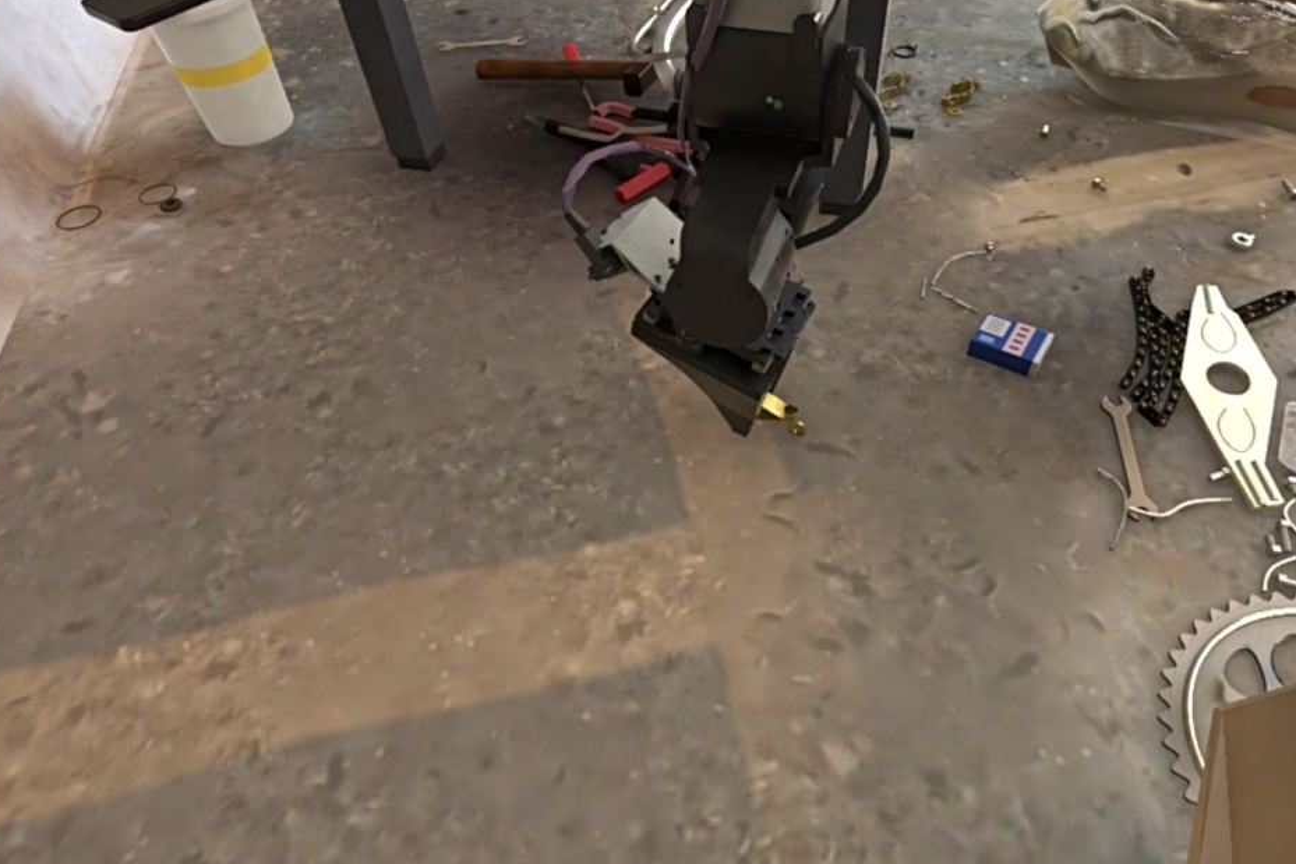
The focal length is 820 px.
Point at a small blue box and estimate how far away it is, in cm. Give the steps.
Location: (1000, 337)
Edge pixels: (975, 331), (1044, 357)
Size in the image = sqrt((1044 - 975)^2 + (357 - 331)^2) = 74 px
Real size: about 5.7 cm
Depth = focal length * real size / size in the image = 820 * 5.7 / 74 = 63.2 cm
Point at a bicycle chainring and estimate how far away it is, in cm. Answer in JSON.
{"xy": [1288, 620], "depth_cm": 50.9}
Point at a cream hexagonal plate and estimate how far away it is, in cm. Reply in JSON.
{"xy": [1221, 342], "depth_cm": 65.6}
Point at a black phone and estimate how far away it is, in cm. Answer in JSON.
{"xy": [154, 4], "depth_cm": 80.0}
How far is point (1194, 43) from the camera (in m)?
0.842
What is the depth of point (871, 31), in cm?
66.9
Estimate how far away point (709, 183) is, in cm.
41.7
